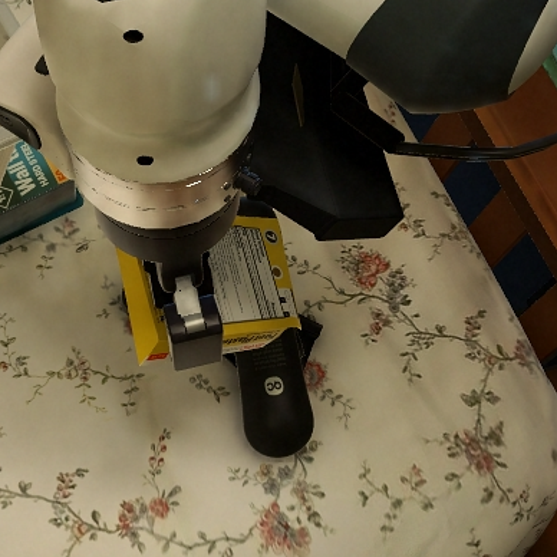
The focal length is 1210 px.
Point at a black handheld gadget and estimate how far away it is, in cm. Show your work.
Pixel: (289, 408)
Opposite edges: (241, 402), (307, 388)
Size in the image = √((307 - 241)² + (402 - 388)²) = 67 px
Real size ≈ 4.9 cm
Depth = focal length · real size / size in the image = 1210 · 4.9 / 67 = 88.5 cm
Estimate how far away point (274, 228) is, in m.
0.766
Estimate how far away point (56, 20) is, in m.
0.425
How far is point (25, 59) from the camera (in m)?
0.555
